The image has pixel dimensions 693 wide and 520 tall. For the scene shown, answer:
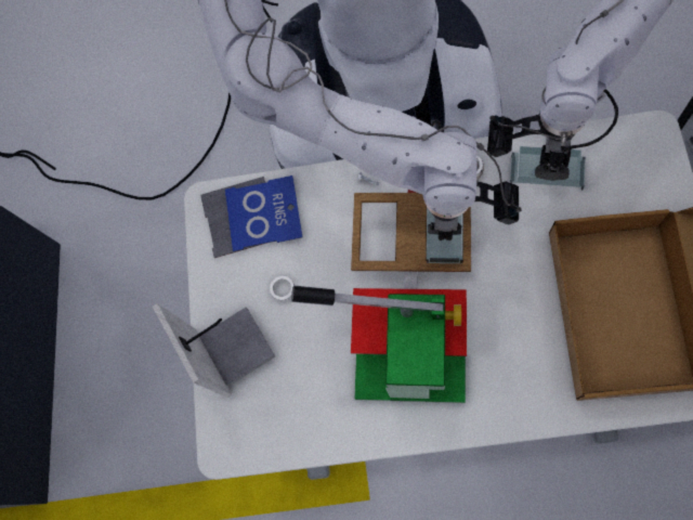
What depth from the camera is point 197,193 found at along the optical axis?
1.512 meters

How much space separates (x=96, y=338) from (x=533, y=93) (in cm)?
150.5

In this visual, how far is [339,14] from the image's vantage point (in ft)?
4.240

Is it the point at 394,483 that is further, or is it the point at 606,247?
the point at 394,483

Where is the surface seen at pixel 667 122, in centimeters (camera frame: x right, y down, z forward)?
(63.0, -26.9, 143.8)

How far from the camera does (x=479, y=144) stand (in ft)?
3.610

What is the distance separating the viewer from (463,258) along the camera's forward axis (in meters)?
1.327

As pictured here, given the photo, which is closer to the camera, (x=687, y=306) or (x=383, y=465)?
(x=687, y=306)

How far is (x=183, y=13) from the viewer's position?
2495 mm

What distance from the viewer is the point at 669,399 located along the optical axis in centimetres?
128.6

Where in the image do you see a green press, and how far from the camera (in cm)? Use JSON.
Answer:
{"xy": [418, 327], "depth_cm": 118.8}

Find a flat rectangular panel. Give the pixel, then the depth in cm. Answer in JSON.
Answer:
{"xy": [259, 211], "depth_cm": 147.5}

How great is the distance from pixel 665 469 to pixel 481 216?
3.068ft

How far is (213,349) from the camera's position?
1.388 meters

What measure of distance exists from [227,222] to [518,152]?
1.960 feet

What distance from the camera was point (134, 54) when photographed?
2.470m

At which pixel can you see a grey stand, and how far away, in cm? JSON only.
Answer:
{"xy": [225, 340], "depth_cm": 139.1}

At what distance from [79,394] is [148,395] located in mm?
211

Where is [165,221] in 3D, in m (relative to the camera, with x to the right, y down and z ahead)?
(-0.560, -0.119, 2.265)
